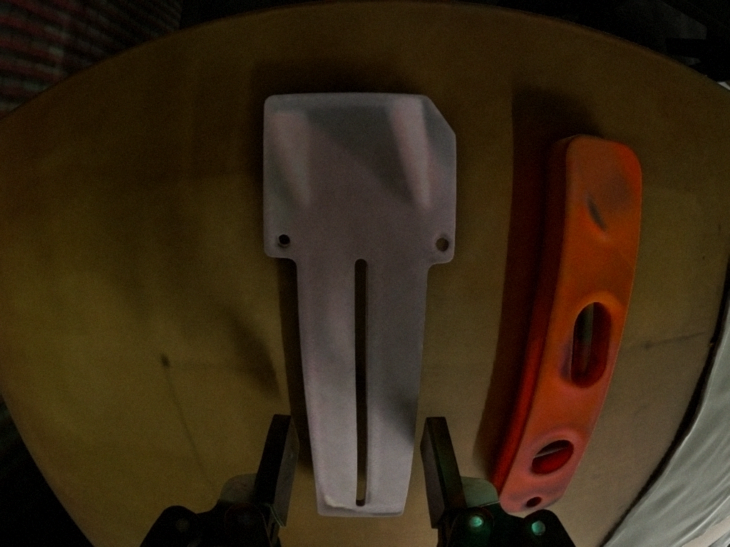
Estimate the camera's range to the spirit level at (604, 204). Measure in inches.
It's about 3.6 in away.

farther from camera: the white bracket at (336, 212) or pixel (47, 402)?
Pixel (47, 402) is further.

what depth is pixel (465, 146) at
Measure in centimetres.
Pixel (465, 146) sits about 10.7 cm away.

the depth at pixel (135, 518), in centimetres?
Somewhere near 16.4 cm.

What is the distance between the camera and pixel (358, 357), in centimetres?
I'd estimate 12.5 cm.

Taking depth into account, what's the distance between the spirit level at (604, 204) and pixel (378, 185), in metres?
I get 0.077 m.

